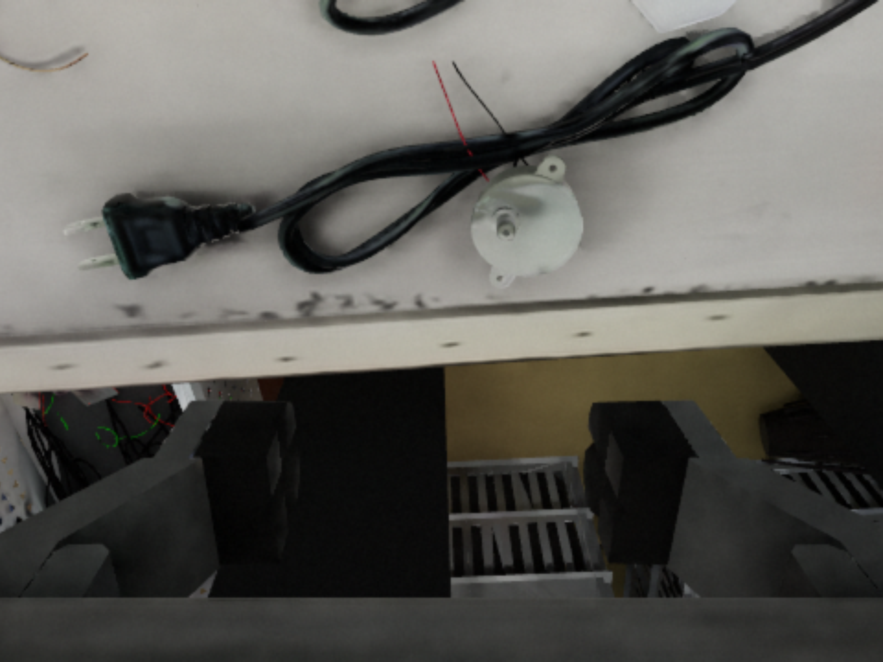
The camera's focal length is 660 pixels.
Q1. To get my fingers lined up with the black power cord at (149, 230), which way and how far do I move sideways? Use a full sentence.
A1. Measured left/right from the fingertips, the black power cord at (149, 230) sits 9.4 cm to the left.

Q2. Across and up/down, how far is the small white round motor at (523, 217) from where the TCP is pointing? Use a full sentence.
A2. Lining the jaws up with the small white round motor at (523, 217) requires a translation of 2.8 cm to the right and 0.6 cm up.

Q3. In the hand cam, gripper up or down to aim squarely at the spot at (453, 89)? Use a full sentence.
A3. To aim directly at the spot at (453, 89), the end effector must shift, in its own camera frame, up.

